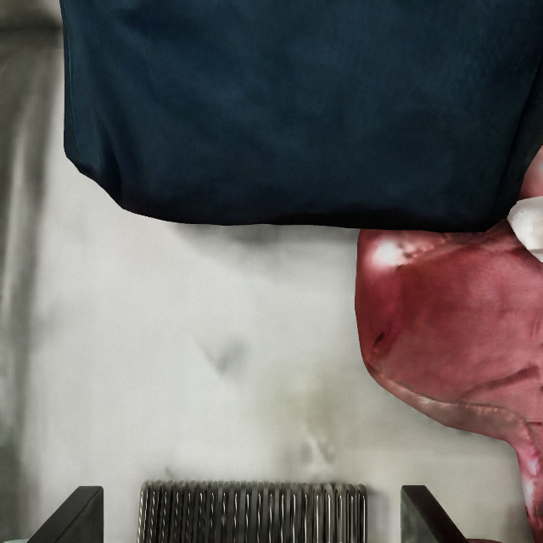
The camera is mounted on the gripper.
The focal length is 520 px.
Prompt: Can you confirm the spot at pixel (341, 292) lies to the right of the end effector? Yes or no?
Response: Yes.

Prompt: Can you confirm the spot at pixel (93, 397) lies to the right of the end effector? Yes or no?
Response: No.

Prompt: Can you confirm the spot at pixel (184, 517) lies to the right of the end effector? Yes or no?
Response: No.

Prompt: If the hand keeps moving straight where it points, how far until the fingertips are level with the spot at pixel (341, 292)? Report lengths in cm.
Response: Approximately 4.9 cm.

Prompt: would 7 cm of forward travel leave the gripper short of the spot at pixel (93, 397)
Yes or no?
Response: No.

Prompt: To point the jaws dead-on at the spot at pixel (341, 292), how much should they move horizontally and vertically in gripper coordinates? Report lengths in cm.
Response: Move the gripper 3.4 cm right and 6.4 cm up.

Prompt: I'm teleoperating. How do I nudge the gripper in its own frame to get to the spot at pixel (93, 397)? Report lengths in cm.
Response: The fingertips will meet the spot at pixel (93, 397) after a gripper-frame move of 6.4 cm left, 2.4 cm up and 3.6 cm forward.

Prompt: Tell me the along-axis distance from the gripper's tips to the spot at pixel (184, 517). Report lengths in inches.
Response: 1.1 in along the approach axis.

